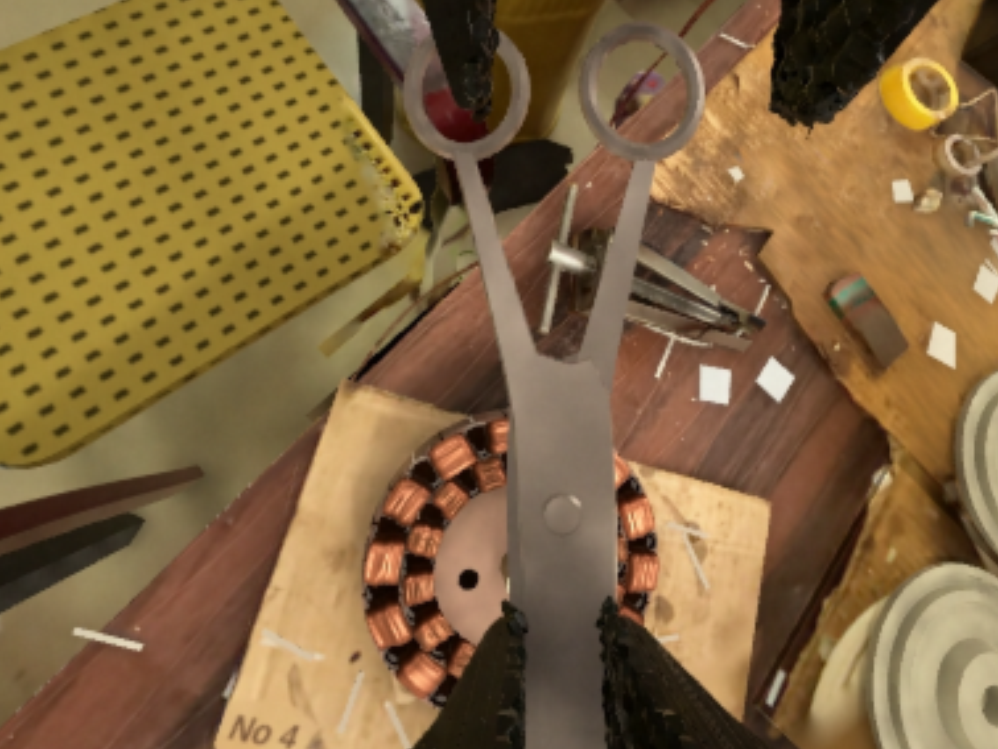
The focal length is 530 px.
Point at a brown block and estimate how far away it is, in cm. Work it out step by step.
Pixel: (872, 325)
Edges: (836, 279), (897, 360)
Size in pixels = √((897 − 836)² + (360 − 279)²) = 101 px
Real size ≈ 6.4 cm
Distance = focal length × real size / size in pixels = 530 × 6.4 / 101 = 33.6 cm
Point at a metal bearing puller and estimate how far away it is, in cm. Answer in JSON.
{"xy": [679, 278], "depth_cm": 29.8}
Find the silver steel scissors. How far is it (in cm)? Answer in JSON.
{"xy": [566, 602], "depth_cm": 8.8}
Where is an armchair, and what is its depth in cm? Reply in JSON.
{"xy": [157, 230], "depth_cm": 51.5}
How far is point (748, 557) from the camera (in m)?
0.292
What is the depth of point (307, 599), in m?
0.235
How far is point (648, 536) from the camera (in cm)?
25.0
